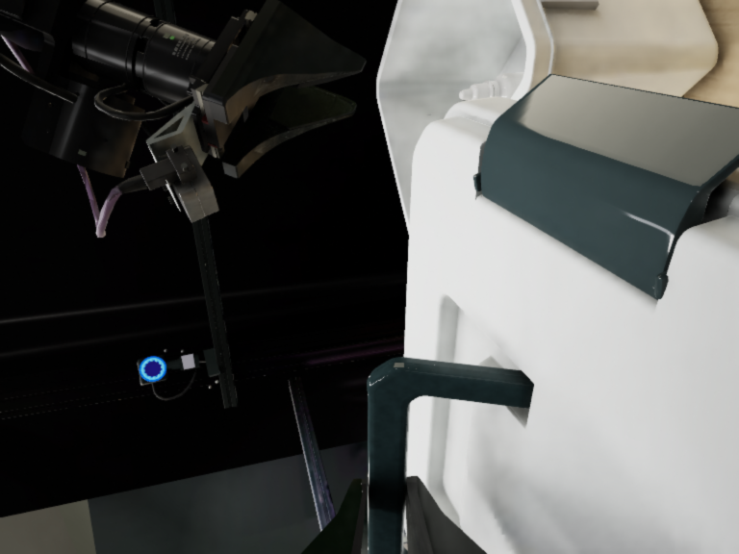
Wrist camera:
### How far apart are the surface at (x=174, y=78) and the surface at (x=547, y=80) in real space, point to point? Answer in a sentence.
The distance of the surface at (x=174, y=78) from the surface at (x=547, y=80) is about 319 millimetres.

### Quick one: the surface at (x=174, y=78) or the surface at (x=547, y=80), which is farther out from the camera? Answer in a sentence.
Comparing the surface at (x=547, y=80) with the surface at (x=174, y=78), the object at greater depth is the surface at (x=174, y=78).

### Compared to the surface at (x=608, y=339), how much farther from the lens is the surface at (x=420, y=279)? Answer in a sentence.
The surface at (x=420, y=279) is farther from the camera than the surface at (x=608, y=339) by 96 millimetres.

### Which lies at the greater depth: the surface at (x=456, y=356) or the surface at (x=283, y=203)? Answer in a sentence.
As for the surface at (x=456, y=356) and the surface at (x=283, y=203), the farther away is the surface at (x=283, y=203).

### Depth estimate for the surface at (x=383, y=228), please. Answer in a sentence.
Measured from the camera, the surface at (x=383, y=228) is 1809 millimetres away.

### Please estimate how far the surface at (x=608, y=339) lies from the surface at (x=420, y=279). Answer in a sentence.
The direct distance between the surface at (x=608, y=339) and the surface at (x=420, y=279) works out to 102 millimetres.

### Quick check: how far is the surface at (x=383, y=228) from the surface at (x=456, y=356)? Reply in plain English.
Straight-line distance, the surface at (x=383, y=228) to the surface at (x=456, y=356): 1613 millimetres.

